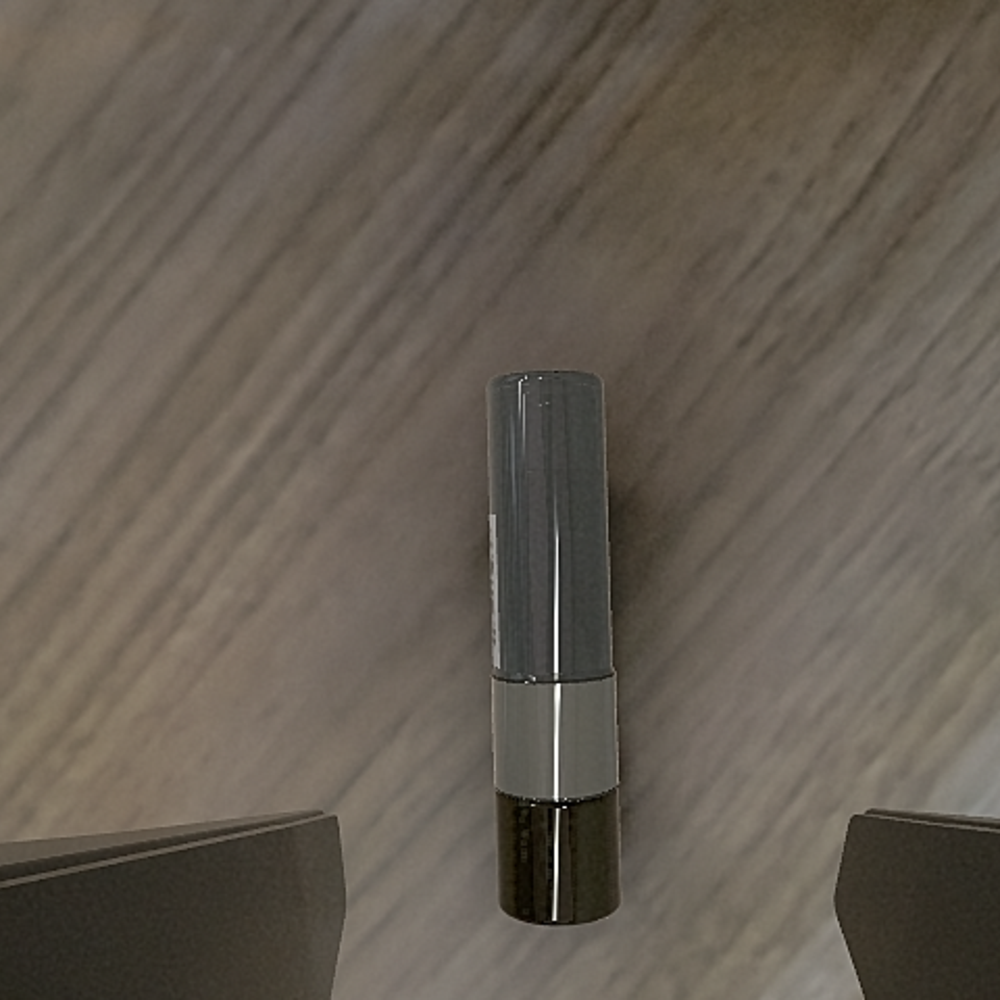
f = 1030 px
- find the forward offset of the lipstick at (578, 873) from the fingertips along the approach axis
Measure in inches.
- 1.3 in.
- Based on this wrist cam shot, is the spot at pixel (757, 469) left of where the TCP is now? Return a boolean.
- False
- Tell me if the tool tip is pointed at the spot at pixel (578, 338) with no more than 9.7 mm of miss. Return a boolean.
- False
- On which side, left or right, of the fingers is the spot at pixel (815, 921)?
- Right.
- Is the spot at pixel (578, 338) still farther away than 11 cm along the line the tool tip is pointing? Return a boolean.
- False
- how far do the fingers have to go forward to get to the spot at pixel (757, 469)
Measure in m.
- 0.074 m.
